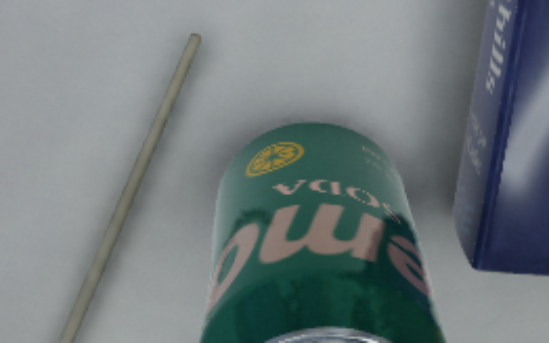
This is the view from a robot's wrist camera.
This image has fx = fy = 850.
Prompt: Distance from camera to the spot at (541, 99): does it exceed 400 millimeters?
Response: No.

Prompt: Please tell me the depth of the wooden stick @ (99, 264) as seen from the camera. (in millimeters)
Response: Somewhere near 313 millimeters.

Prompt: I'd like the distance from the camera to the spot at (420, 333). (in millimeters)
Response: Around 199 millimeters.

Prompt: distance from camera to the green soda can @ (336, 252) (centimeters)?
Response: Roughly 20.8 centimeters from the viewpoint.

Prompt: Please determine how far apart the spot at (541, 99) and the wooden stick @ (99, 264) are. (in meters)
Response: Close to 0.164 meters.

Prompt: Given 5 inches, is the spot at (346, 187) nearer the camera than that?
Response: No.

